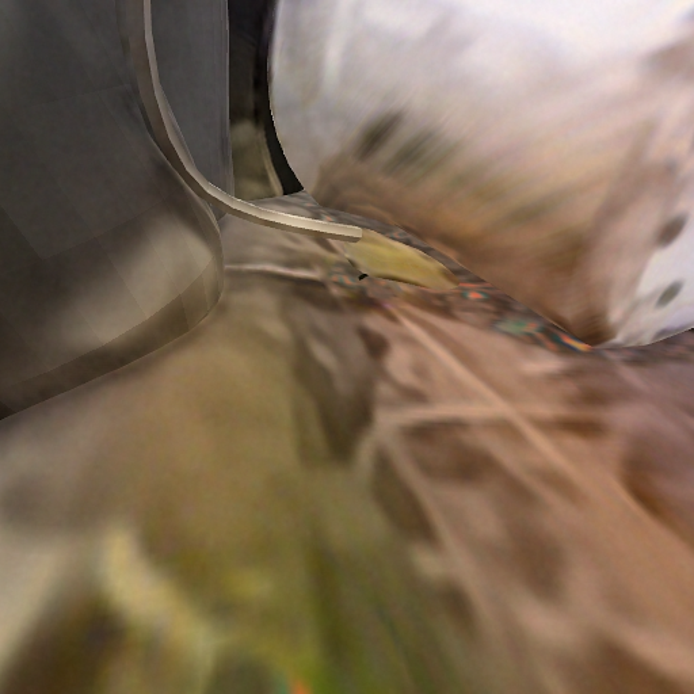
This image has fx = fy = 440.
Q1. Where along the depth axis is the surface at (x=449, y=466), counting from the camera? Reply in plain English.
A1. Approximately 4.5 inches.

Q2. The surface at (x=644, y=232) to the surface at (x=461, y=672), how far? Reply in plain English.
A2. Somewhere around 4.8 inches.

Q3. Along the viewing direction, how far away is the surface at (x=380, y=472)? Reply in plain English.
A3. It's 4.3 inches away.

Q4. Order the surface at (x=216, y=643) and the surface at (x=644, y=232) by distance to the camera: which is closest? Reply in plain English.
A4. The surface at (x=216, y=643).

